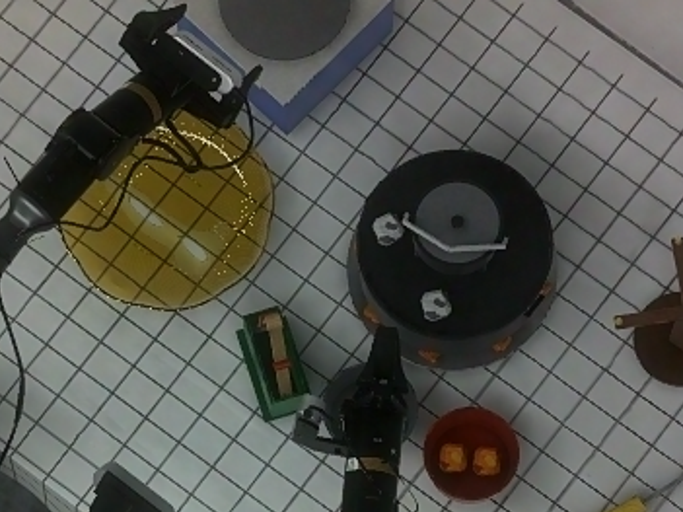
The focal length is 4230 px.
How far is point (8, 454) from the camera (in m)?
4.791
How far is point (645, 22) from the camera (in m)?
4.792
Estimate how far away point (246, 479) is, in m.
4.775
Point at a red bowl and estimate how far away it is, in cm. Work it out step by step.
Pixel: (450, 429)
Endpoints: (436, 420), (504, 488)
Apparent span = sqrt((504 - 436)^2 + (488 - 420)^2) = 96 px
Real span ≈ 11.0 cm
Distance = focal length * real span / apparent span = 4230 * 11.0 / 96 = 484.7 cm
